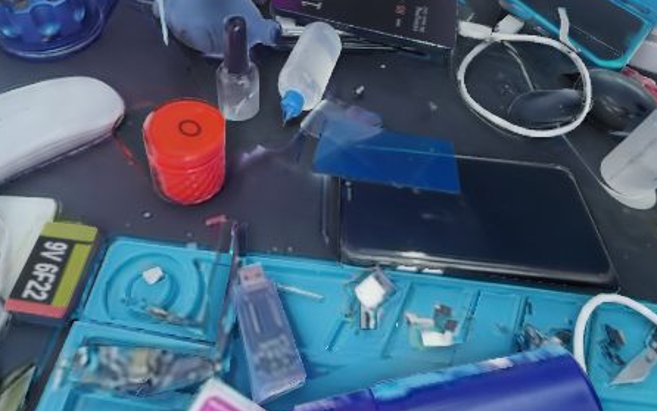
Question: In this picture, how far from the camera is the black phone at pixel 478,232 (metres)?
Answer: It's about 0.276 metres away.

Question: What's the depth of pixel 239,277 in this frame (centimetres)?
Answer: Depth: 24.1 centimetres.

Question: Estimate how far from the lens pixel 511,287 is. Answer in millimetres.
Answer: It's 269 millimetres away.

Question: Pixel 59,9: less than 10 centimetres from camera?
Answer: Nope

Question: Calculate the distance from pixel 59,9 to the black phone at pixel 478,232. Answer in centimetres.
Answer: roughly 30.5 centimetres

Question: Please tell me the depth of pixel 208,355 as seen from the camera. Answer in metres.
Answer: The camera is 0.222 metres from pixel 208,355.

